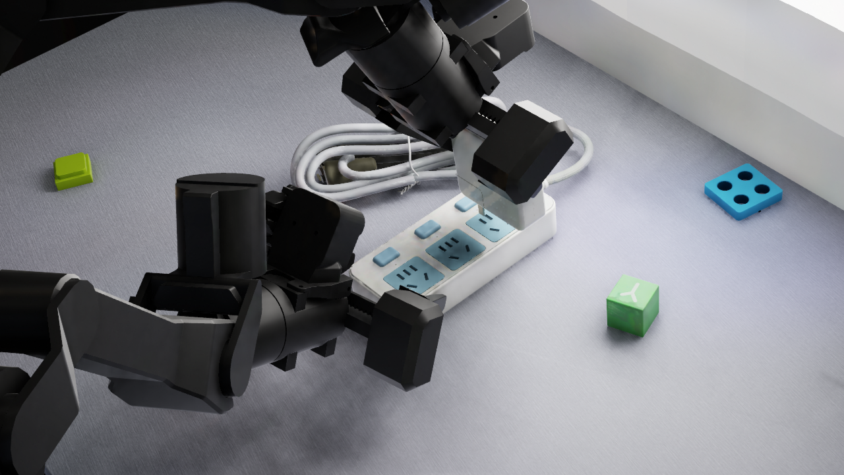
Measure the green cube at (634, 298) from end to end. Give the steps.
Physical size ≈ 4.0 cm
Edge pixels: (624, 331), (641, 279)
Apparent size = √((641 - 624)² + (331 - 279)²) = 55 px
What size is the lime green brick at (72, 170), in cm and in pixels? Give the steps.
Physical size ≈ 3.3 cm
Edge pixels: (54, 175), (90, 166)
Apparent size = √((90 - 54)² + (175 - 166)²) = 37 px
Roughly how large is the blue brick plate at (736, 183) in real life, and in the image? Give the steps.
Physical size ≈ 4.7 cm
Edge pixels: (717, 204), (768, 179)
Apparent size = √((768 - 717)² + (204 - 179)²) = 57 px
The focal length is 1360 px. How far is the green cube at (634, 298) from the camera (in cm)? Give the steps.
Depth = focal length · physical size / apparent size = 1360 · 4.0 / 55 = 98.9 cm
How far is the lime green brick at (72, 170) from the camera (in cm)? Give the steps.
Depth = focal length · physical size / apparent size = 1360 · 3.3 / 37 = 121.3 cm
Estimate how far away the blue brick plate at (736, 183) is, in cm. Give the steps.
Depth = focal length · physical size / apparent size = 1360 · 4.7 / 57 = 112.1 cm
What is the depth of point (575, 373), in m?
0.977
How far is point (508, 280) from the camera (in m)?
1.056
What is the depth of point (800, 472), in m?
0.891
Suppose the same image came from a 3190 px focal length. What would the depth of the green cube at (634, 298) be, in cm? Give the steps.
Depth = focal length · physical size / apparent size = 3190 · 4.0 / 55 = 232.0 cm
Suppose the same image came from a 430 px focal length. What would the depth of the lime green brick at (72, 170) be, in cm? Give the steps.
Depth = focal length · physical size / apparent size = 430 · 3.3 / 37 = 38.4 cm
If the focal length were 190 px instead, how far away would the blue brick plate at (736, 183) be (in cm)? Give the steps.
Depth = focal length · physical size / apparent size = 190 · 4.7 / 57 = 15.7 cm
